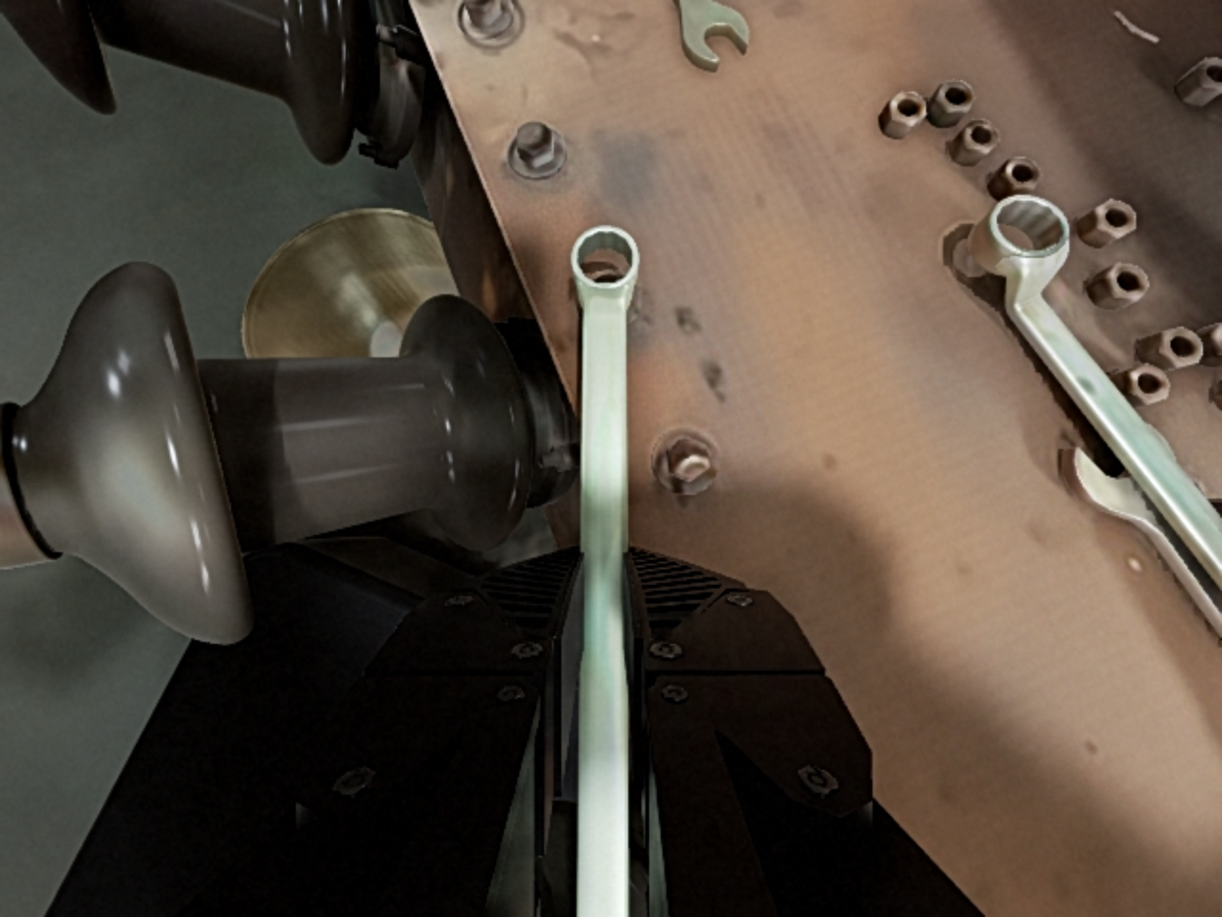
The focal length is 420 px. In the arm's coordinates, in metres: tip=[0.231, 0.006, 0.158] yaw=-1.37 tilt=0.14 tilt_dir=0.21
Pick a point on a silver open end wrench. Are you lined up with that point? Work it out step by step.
Silver open end wrench: pixel (1137, 503)
Spot straight below the gripper: (607, 558)
Offset right in the image ≈ 0.186 m
Offset up in the image ≈ 0.026 m
Image right, in the arm's axes = (cos(yaw), sin(yaw)) = (cos(-1.37), sin(-1.37)) = (0.199, -0.980)
Image up, in the arm's axes = (-sin(yaw), cos(yaw)) = (0.980, 0.199)
Move = offset right × image right + offset up × image up = 0.186 × (0.199, -0.980) + 0.026 × (0.980, 0.199) = (0.062, -0.177) m
Target = tip + move = (0.231, 0.006) + (0.062, -0.177) = (0.293, -0.171) m
Distance to move = √(0.062² + (-0.177)²) = 0.188 m
Lined up (within 0.02 m)? 0.188 ≥ 0.02, so no
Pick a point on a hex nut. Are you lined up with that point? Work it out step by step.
Hex nut: pixel (1022, 178)
Spot straight below the gripper: (607, 558)
Offset right in the image ≈ 0.166 m
Offset up in the image ≈ 0.155 m
Image right, in the arm's axes = (cos(yaw), sin(yaw)) = (cos(-1.37), sin(-1.37)) = (0.199, -0.980)
Image up, in the arm's axes = (-sin(yaw), cos(yaw)) = (0.980, 0.199)
Move = offset right × image right + offset up × image up = 0.166 × (0.199, -0.980) + 0.155 × (0.980, 0.199) = (0.185, -0.132) m
Target = tip + move = (0.231, 0.006) + (0.185, -0.132) = (0.416, -0.126) m
Distance to move = √(0.185² + (-0.132)²) = 0.227 m
Lined up (within 0.02 m)? 0.227 ≥ 0.02, so no
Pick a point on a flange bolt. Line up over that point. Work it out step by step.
Flange bolt: pixel (537, 149)
Spot straight below the gripper: (607, 558)
Offset right in the image ≈ -0.027 m
Offset up in the image ≈ 0.166 m
Image right, in the arm's axes = (cos(yaw), sin(yaw)) = (cos(-1.37), sin(-1.37)) = (0.199, -0.980)
Image up, in the arm's axes = (-sin(yaw), cos(yaw)) = (0.980, 0.199)
Move = offset right × image right + offset up × image up = -0.027 × (0.199, -0.980) + 0.166 × (0.980, 0.199) = (0.157, 0.059) m
Target = tip + move = (0.231, 0.006) + (0.157, 0.059) = (0.388, 0.065) m
Distance to move = √(0.157² + 0.059²) = 0.168 m
Already lined up (within 0.02 m)? 0.168 ≥ 0.02, so no
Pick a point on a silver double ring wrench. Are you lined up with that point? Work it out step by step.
Silver double ring wrench: pixel (1083, 373)
Spot straight below the gripper: (607, 558)
Offset right in the image ≈ 0.172 m
Offset up in the image ≈ 0.073 m
Image right, in the arm's axes = (cos(yaw), sin(yaw)) = (cos(-1.37), sin(-1.37)) = (0.199, -0.980)
Image up, in the arm's axes = (-sin(yaw), cos(yaw)) = (0.980, 0.199)
Move = offset right × image right + offset up × image up = 0.172 × (0.199, -0.980) + 0.073 × (0.980, 0.199) = (0.106, -0.154) m
Target = tip + move = (0.231, 0.006) + (0.106, -0.154) = (0.337, -0.148) m
Distance to move = √(0.106² + (-0.154)²) = 0.187 m
Lined up (within 0.02 m)? 0.187 ≥ 0.02, so no
